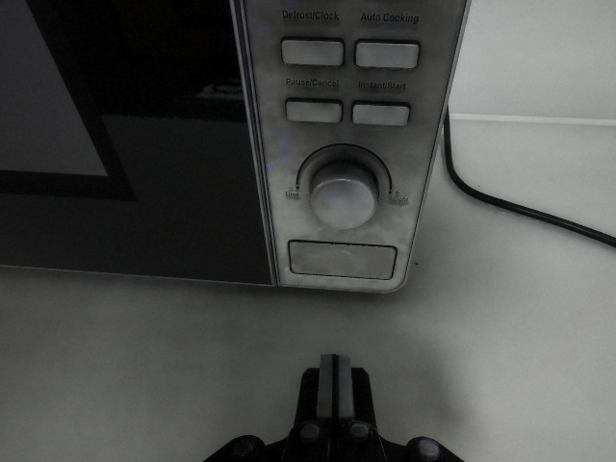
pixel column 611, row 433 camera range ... 6 inches
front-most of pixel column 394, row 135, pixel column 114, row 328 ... pixel column 394, row 135
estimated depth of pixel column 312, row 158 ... 6 inches
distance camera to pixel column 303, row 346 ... 8 inches
